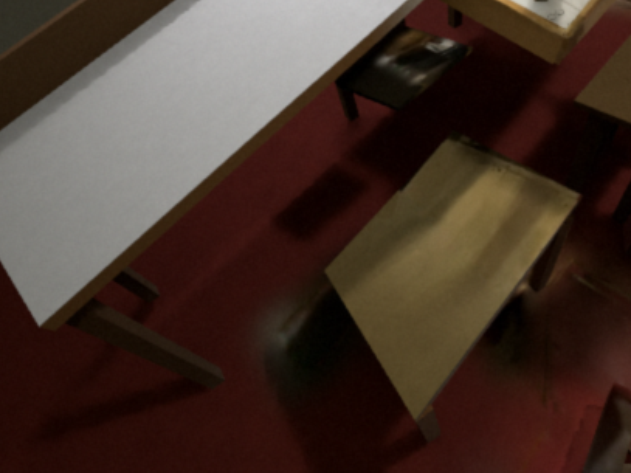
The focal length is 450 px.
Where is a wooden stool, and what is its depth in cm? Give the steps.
Location: (405, 265)
Edge pixels: (378, 358), (517, 162)
Apparent size = √((517 − 378)² + (358 − 162)²) = 240 px
Actual size ≈ 54.6 cm
Distance from the camera = focal length × actual size ÷ apparent size = 450 × 54.6 ÷ 240 = 102.4 cm
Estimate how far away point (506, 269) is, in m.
0.927
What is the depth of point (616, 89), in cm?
111.9
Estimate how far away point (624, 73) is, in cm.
114.1
